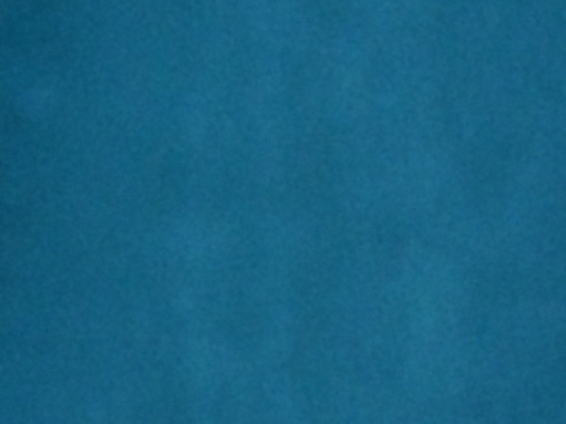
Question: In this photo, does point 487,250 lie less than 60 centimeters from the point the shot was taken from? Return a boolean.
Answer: true

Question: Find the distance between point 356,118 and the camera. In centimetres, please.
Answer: 30.7

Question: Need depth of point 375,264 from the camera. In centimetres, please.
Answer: 31.2

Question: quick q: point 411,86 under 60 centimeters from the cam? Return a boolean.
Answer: true

